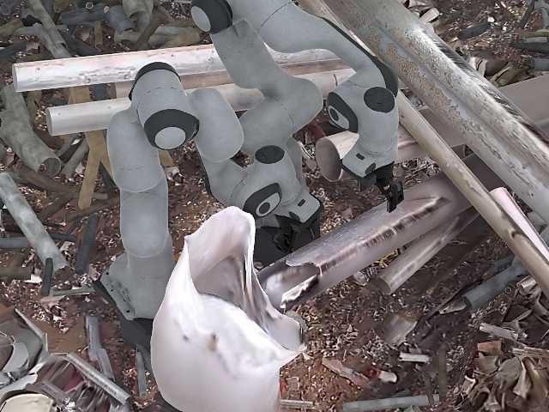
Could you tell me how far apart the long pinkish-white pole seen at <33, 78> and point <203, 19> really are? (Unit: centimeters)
Approximately 70 cm
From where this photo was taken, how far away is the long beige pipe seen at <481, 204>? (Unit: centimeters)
Approximately 420 cm
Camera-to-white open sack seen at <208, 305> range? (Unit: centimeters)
Approximately 401 cm
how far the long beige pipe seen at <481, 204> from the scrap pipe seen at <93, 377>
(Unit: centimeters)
Approximately 103 cm
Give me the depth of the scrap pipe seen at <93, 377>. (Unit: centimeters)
Approximately 436 cm
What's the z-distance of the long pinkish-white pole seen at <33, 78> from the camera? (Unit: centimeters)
Approximately 464 cm
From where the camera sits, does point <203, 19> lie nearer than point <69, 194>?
Yes
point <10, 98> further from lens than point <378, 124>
Yes
